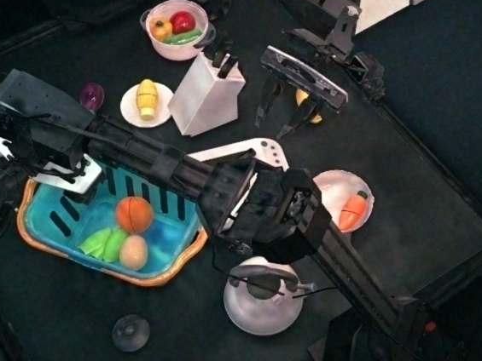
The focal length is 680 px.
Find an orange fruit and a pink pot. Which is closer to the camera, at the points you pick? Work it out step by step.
Orange fruit: pixel (145, 218), depth ≈ 109.0 cm
Pink pot: pixel (173, 49), depth ≈ 127.8 cm
Depths: 109.0 < 127.8
Answer: orange fruit
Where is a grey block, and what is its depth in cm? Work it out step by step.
Position in the image: (200, 97)
Edges: (180, 83), (237, 117)
Span in pixels = √((237 - 180)² + (117 - 83)²) = 66 px
True span ≈ 11.9 cm
Distance = focal length · true span / span in pixels = 680 · 11.9 / 66 = 122.6 cm
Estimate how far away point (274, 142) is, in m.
1.200
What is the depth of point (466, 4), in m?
1.731
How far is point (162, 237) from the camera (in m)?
1.123
